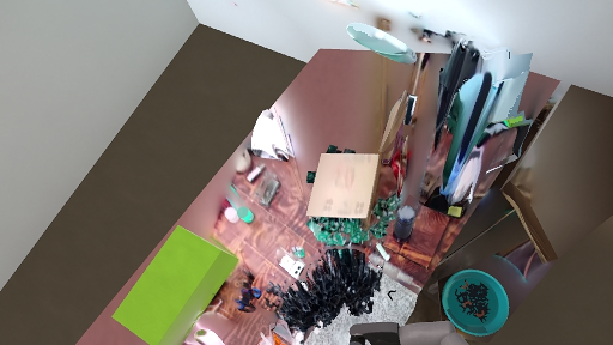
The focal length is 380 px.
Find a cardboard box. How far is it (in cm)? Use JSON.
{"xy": [340, 198], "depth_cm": 171.4}
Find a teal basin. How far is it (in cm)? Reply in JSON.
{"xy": [502, 313], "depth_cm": 182.6}
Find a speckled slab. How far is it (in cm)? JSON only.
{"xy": [400, 304], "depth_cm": 169.7}
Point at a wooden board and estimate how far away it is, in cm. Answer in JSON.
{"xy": [420, 254], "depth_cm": 178.1}
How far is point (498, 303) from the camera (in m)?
1.882
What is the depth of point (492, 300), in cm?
191.9
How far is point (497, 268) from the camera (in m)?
1.975
